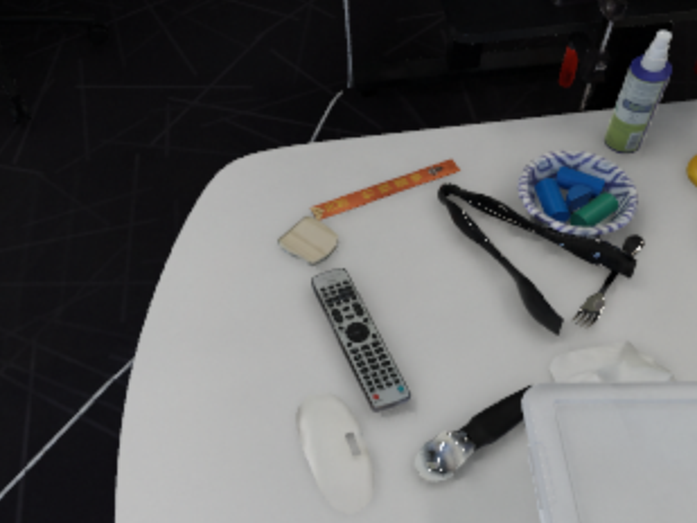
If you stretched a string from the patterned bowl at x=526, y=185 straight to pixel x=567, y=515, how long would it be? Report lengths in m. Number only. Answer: 0.50
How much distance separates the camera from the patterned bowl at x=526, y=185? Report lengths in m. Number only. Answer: 1.24
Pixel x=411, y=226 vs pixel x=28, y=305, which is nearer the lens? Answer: pixel x=411, y=226
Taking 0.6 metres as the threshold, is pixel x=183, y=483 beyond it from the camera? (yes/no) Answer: yes
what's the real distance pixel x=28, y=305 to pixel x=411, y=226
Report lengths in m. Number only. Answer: 1.17
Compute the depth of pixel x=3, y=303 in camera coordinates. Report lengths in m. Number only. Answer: 2.02
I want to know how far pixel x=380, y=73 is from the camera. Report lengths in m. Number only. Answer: 2.45
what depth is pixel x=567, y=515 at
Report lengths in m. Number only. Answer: 0.87
